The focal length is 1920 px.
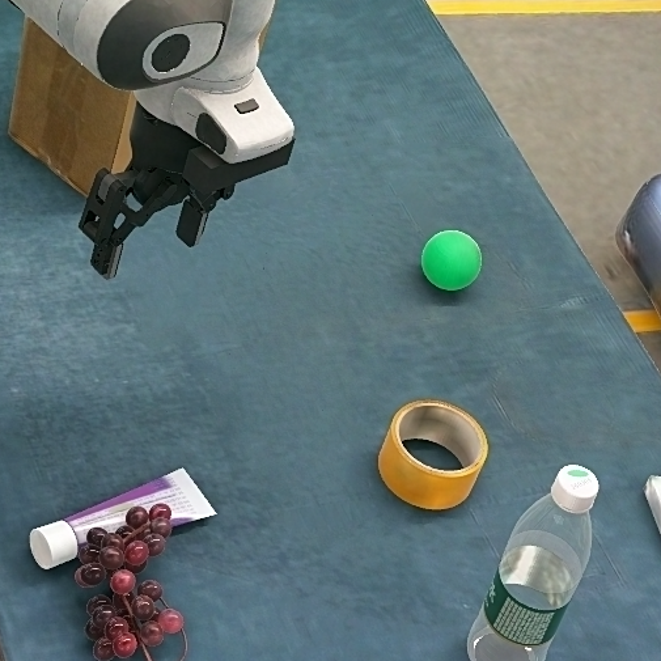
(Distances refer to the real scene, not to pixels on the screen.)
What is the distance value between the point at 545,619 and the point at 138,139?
497mm

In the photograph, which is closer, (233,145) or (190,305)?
(233,145)

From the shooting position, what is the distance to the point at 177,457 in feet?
5.511

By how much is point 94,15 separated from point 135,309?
1.680 feet

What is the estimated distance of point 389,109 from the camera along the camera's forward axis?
209.4 cm

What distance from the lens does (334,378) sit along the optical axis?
1.791 m

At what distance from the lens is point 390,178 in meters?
2.013

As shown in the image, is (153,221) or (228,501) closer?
(228,501)

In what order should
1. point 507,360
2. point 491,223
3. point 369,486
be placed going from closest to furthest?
point 369,486 < point 507,360 < point 491,223

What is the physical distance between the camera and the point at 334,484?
170.2 centimetres

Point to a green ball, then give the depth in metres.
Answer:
(443, 268), 1.876 metres

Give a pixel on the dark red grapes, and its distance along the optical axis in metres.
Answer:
(147, 538), 1.560 metres

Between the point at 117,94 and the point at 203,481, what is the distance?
0.377 metres

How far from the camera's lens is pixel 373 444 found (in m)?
1.747

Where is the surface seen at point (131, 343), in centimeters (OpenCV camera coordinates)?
(-18.2, 1.2, 176.0)

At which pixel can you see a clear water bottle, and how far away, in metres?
(541, 539), 1.484 metres

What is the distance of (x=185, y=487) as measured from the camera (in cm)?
164.2

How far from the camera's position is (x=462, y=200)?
2016 millimetres

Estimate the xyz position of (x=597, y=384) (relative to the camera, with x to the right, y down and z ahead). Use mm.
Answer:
(260, 52, 1873)

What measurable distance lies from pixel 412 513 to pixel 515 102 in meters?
1.831
